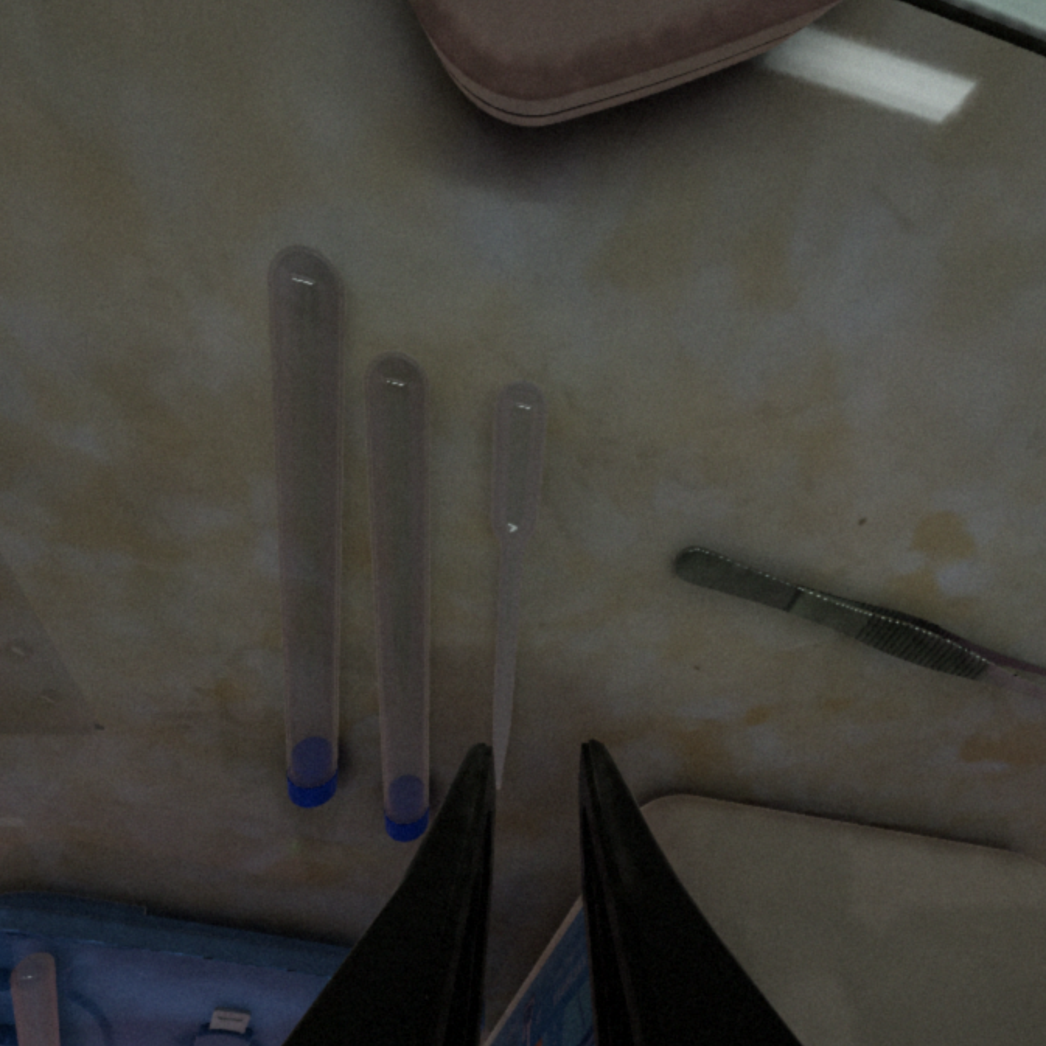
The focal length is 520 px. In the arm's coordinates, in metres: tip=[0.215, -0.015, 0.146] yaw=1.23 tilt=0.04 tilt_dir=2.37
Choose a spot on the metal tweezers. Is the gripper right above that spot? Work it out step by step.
Metal tweezers: pixel (941, 647)
Going straight down, the gripper lands at: (532, 605)
Offset right in the image ≈ 0.114 m
Offset up in the image ≈ -0.006 m
Image right, in the arm's axes = (cos(yaw), sin(yaw)) = (cos(1.23), sin(1.23)) = (0.334, 0.942)
Image up, in the arm's axes = (-sin(yaw), cos(yaw)) = (-0.942, 0.334)
Move = offset right × image right + offset up × image up = 0.114 × (0.334, 0.942) + (-0.006) × (-0.942, 0.334) = (0.044, 0.105) m
New position = tip + move = (0.215, -0.015) + (0.044, 0.105) = (0.259, 0.090) m
Distance to move = √(0.044² + 0.105²) = 0.114 m
Lined up (within 0.02 m)? 0.114 ≥ 0.02, so no
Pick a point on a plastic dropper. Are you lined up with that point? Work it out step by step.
Plastic dropper: pixel (512, 471)
Going straight down, the gripper lands at: (532, 605)
Offset right in the image ≈ -0.005 m
Offset up in the image ≈ 0.046 m
Image right, in the arm's axes = (cos(yaw), sin(yaw)) = (cos(1.23), sin(1.23)) = (0.334, 0.942)
Image up, in the arm's axes = (-sin(yaw), cos(yaw)) = (-0.942, 0.334)
Move = offset right × image right + offset up × image up = -0.005 × (0.334, 0.942) + 0.046 × (-0.942, 0.334) = (-0.045, 0.011) m
New position = tip + move = (0.215, -0.015) + (-0.045, 0.011) = (0.170, -0.004) m
Distance to move = √((-0.045)² + 0.011²) = 0.046 m
Lined up (within 0.02 m)? 0.046 ≥ 0.02, so no
